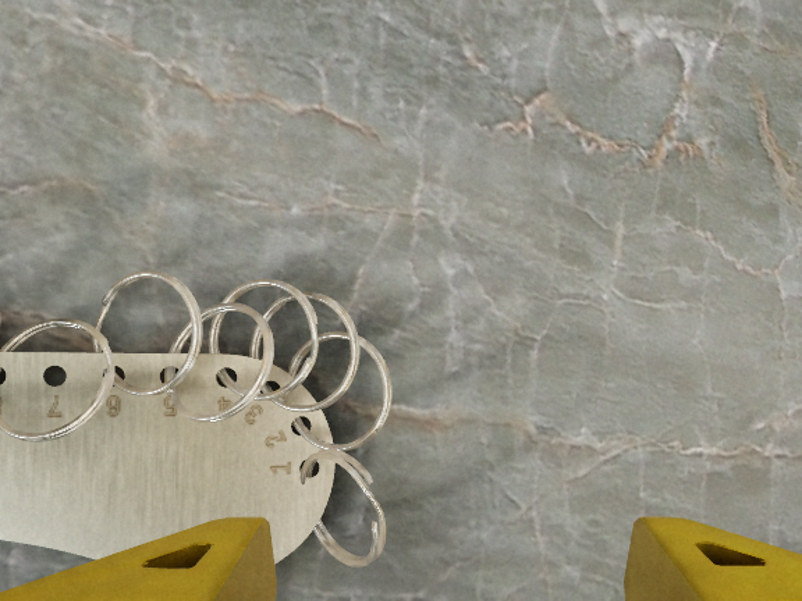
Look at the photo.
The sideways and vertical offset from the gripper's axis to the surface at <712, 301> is 60 mm right and 14 mm down.
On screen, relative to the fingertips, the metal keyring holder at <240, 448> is higher.
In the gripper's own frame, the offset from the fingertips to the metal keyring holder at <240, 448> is 40 mm left, 27 mm down and 52 mm forward.
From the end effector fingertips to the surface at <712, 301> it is 107 mm.
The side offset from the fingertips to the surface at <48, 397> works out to 73 mm left.
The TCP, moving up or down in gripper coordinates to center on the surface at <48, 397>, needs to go 13 mm down.
